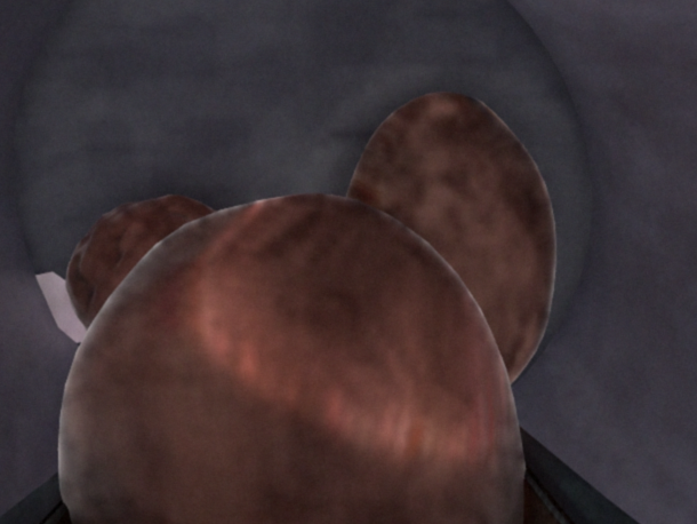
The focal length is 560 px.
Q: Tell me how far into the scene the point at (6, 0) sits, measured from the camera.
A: The distance from the camera to the point at (6, 0) comes out to 145 mm.
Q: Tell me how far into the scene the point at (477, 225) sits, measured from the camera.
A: The distance from the camera to the point at (477, 225) comes out to 166 mm.
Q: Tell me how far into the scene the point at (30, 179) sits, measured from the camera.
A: The distance from the camera to the point at (30, 179) comes out to 190 mm.
